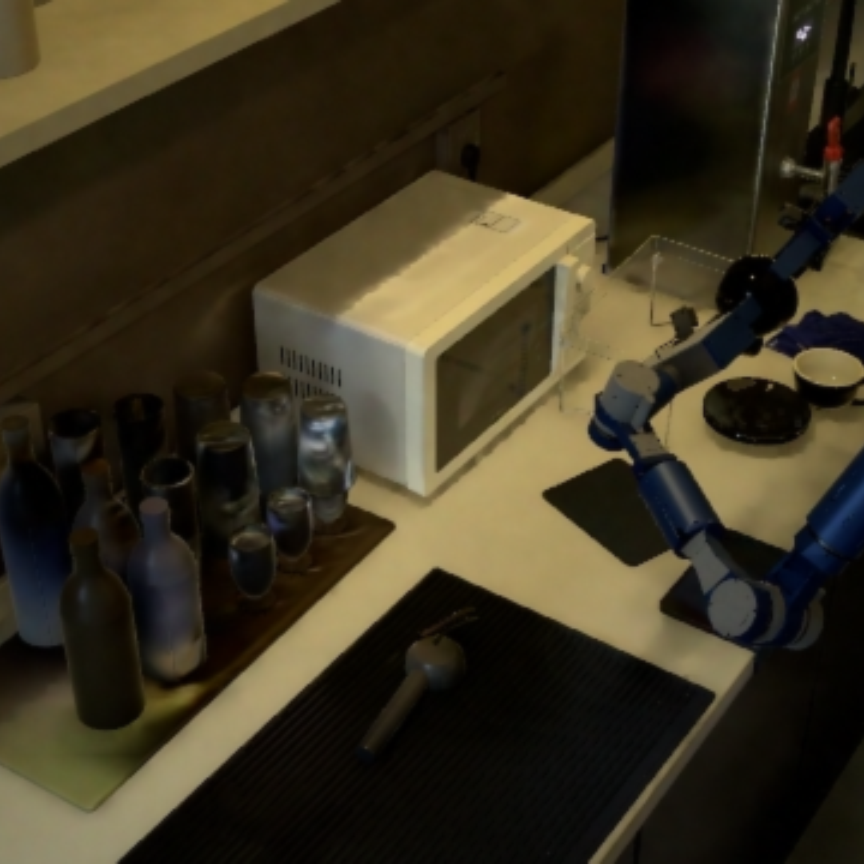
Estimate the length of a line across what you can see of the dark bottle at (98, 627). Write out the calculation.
Actual size ~ 7.7 cm
Edges: (62, 633), (134, 623)
Size in pixels = sqrt((134 - 62)**2 + (633 - 623)**2) = 73 px
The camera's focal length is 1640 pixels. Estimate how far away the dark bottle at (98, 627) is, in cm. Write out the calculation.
Distance = focal length * actual size / size in pixels = 1640 * 7.7 / 73 = 173.0 cm
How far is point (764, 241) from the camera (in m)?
2.632
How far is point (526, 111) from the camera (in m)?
2.798
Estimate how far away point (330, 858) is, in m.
1.759
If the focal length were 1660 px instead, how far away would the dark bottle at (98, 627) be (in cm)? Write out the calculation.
Distance = focal length * actual size / size in pixels = 1660 * 7.7 / 73 = 175.1 cm
